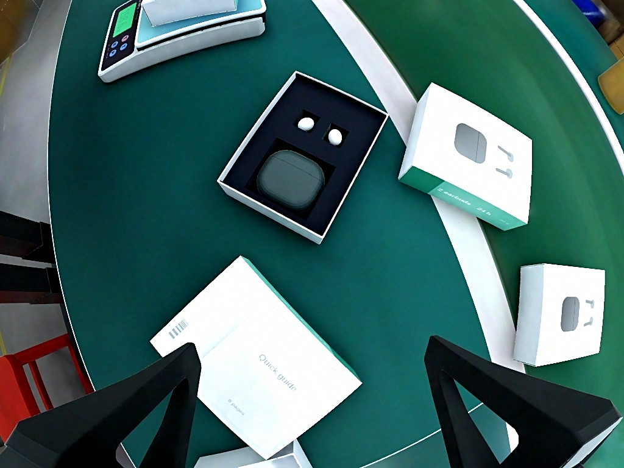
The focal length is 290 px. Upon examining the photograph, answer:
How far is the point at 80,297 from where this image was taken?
0.219 metres

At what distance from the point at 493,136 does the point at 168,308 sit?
13.19 inches

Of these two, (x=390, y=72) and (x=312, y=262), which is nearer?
(x=312, y=262)

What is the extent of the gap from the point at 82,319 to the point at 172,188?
0.530 feet

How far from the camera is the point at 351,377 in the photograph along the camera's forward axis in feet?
0.619

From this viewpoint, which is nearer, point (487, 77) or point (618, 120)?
point (487, 77)

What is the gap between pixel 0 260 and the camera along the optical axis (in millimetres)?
902

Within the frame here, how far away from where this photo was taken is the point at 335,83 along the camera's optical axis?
0.883 feet

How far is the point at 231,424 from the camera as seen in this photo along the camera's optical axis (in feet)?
0.583

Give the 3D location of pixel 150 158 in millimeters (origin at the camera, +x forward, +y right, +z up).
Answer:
(246, -157, 73)

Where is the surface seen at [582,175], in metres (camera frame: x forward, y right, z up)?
(0.278, 0.380, 0.082)

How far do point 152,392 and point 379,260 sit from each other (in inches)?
8.03

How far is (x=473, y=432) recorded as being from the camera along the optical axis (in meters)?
0.076

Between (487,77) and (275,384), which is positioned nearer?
(275,384)

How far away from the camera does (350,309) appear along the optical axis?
233 mm

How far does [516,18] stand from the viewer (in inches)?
12.93

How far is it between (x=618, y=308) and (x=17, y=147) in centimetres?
235.2
